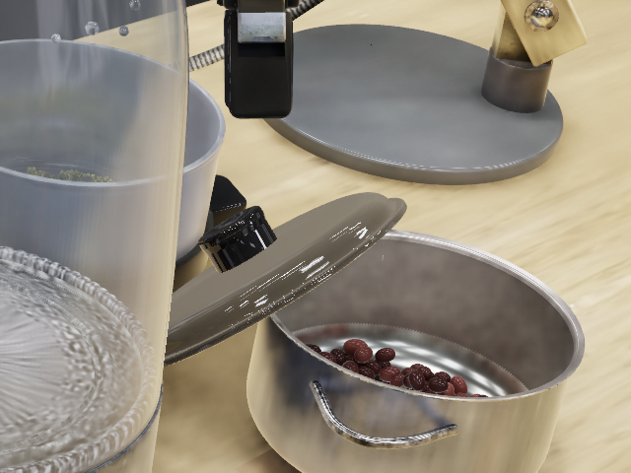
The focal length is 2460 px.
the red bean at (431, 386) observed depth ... 93.7 centimeters
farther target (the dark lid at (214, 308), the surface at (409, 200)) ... the surface at (409, 200)
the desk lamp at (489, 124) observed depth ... 114.1 centimeters
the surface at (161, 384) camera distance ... 85.8 centimeters
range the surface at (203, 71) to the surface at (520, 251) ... 19.6 centimeters
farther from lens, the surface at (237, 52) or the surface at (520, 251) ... the surface at (520, 251)
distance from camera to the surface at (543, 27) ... 112.3 centimeters
